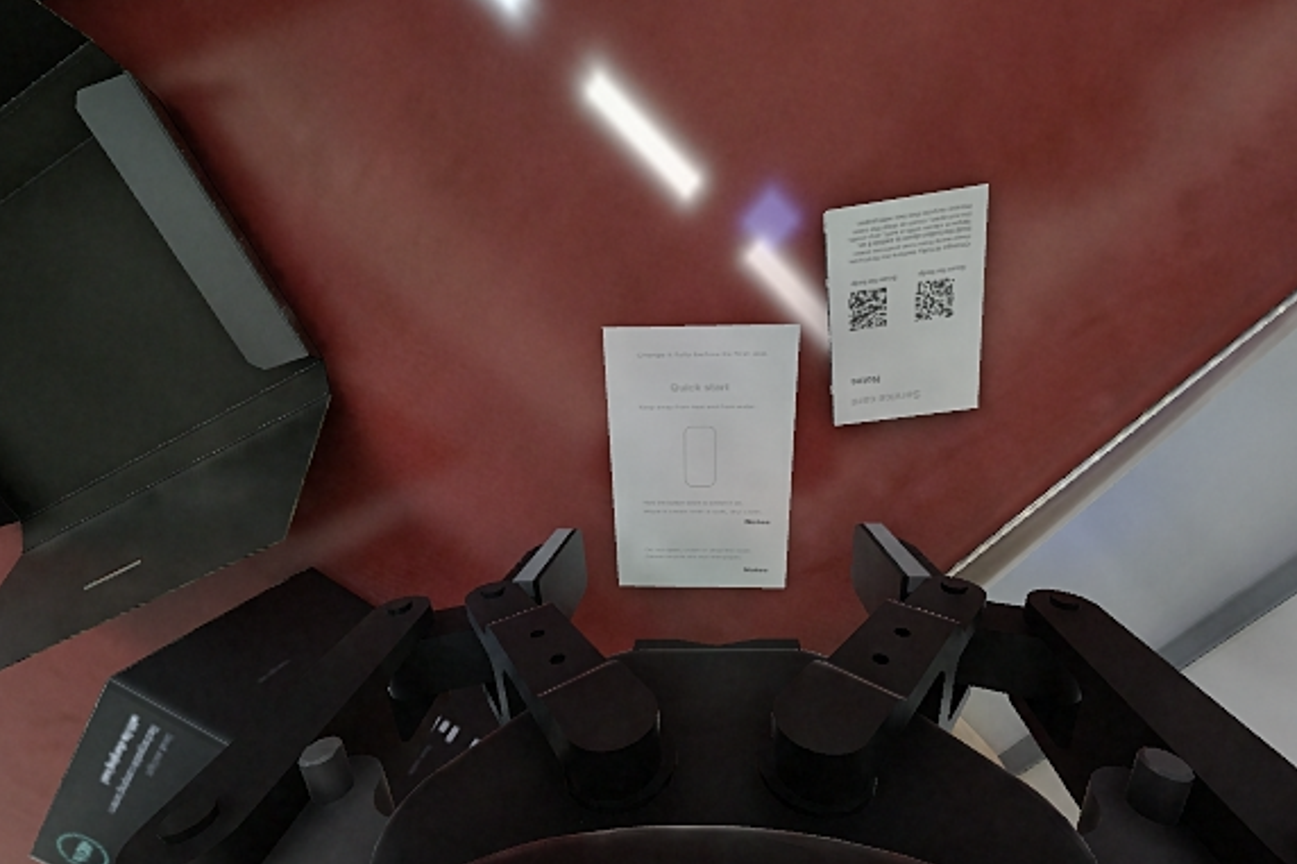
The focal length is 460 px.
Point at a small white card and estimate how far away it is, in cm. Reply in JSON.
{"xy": [878, 293], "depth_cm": 15.7}
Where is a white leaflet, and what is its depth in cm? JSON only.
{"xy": [722, 500], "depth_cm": 18.5}
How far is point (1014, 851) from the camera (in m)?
0.049
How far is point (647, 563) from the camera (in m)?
0.195
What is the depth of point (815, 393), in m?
0.173
